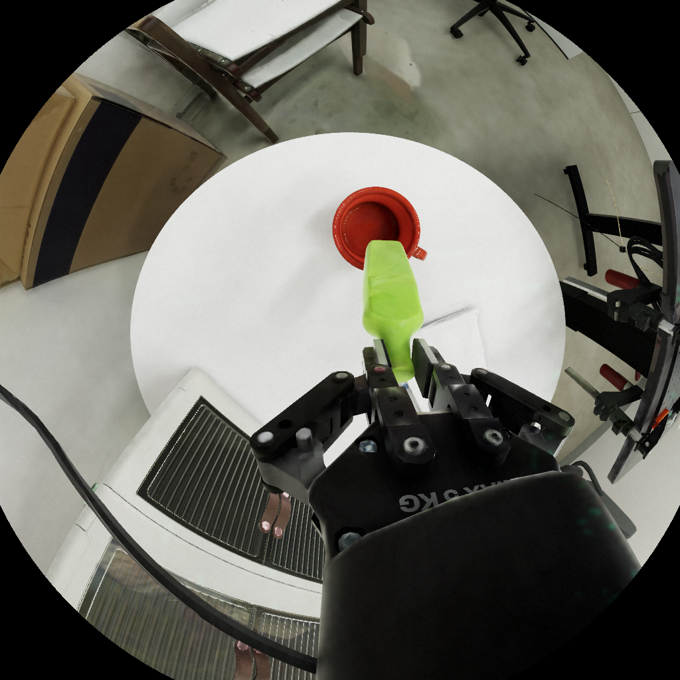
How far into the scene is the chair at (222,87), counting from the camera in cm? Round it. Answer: 38cm
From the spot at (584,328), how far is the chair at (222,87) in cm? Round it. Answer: 102cm
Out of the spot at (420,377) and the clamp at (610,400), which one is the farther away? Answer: the clamp at (610,400)
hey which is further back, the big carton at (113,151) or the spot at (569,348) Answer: the spot at (569,348)
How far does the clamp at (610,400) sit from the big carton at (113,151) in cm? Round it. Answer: 121cm
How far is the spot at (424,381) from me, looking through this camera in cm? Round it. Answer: 14cm
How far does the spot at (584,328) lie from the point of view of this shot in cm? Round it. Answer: 39cm
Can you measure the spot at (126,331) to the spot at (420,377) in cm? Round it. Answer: 90cm
